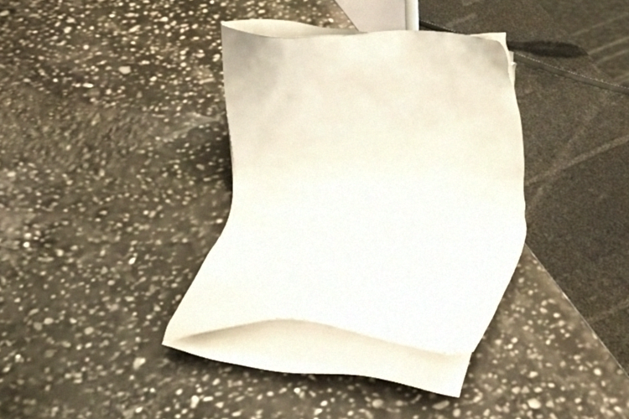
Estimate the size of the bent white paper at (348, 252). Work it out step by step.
Real size ≈ 11.2 cm
Endpoints: (331, 373), (380, 31)
Size in pixels = √((380 − 331)² + (373 − 31)²) = 345 px
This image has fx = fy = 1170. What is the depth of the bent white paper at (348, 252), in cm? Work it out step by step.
Depth = focal length × real size / size in pixels = 1170 × 11.2 / 345 = 38.0 cm
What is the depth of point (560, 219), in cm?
154.5
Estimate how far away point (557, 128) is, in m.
1.668
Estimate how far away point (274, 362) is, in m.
0.377
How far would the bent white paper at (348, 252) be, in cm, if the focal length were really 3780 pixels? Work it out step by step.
Depth = focal length × real size / size in pixels = 3780 × 11.2 / 345 = 122.7 cm
